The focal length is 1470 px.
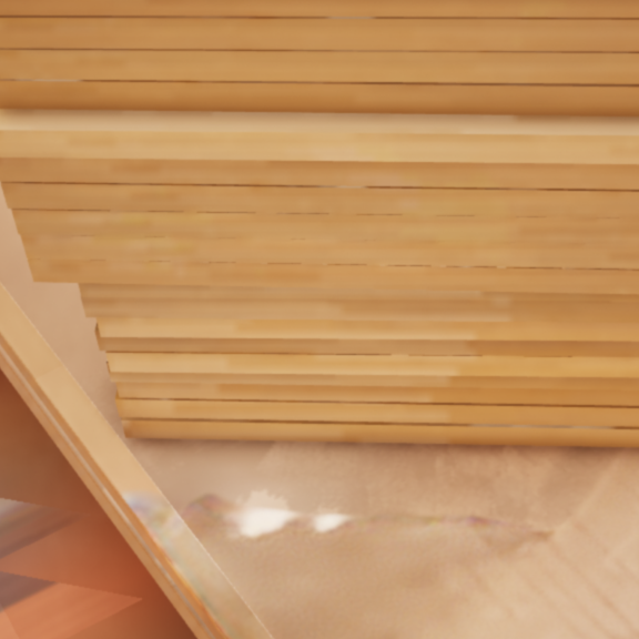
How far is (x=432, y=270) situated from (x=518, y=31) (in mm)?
85

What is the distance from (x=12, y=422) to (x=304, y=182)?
1.133ft

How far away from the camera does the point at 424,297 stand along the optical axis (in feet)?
1.570

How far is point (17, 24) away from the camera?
1.332 ft

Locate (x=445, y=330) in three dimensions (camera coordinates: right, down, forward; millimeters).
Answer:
(42, 4, 491)

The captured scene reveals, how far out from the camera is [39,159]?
0.429m

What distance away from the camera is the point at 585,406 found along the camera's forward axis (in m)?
0.525

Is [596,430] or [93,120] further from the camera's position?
[596,430]

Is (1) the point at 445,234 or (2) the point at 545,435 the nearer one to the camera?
(1) the point at 445,234

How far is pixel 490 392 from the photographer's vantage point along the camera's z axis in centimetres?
52.4

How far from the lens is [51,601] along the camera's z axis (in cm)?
65.1

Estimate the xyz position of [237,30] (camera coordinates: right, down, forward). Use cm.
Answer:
(-2.2, -7.9, 40.0)

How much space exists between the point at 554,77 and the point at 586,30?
0.017 meters

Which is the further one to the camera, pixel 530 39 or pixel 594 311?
pixel 594 311

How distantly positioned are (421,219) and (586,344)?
0.095 metres

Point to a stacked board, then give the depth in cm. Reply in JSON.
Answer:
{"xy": [254, 30], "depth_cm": 40.0}

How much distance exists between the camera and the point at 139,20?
1.315 ft

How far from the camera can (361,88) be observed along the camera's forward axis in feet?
1.341
